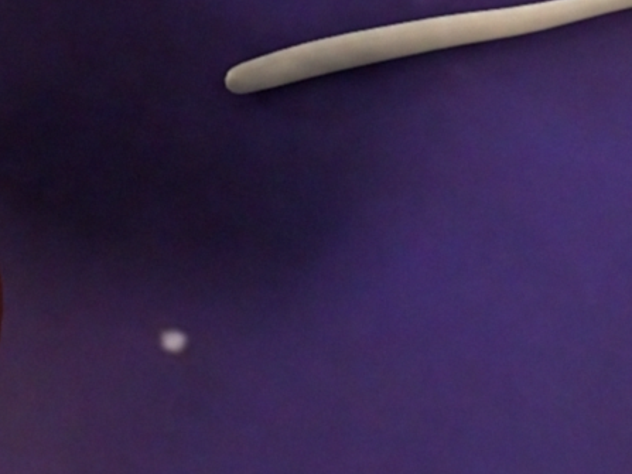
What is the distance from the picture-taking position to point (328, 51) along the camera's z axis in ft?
2.299

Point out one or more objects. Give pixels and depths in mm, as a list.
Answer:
- white toothbrush [359, 51]: 704 mm

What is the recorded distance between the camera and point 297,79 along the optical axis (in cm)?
70.5

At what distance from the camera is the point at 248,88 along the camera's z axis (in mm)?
699

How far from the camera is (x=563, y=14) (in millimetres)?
713

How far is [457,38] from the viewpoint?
71.0 cm

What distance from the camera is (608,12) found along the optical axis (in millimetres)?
721

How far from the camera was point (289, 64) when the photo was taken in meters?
0.698
